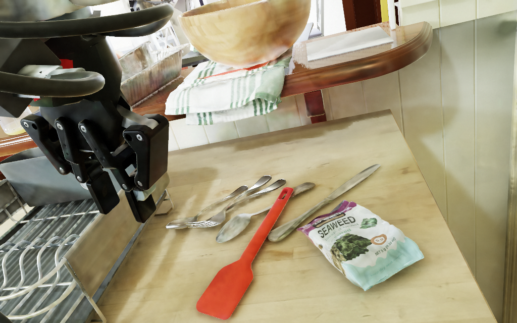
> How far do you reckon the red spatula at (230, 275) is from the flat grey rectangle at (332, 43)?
22.1 inches
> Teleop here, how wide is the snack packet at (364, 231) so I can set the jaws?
3.3 inches
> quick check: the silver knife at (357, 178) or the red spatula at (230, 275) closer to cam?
The red spatula
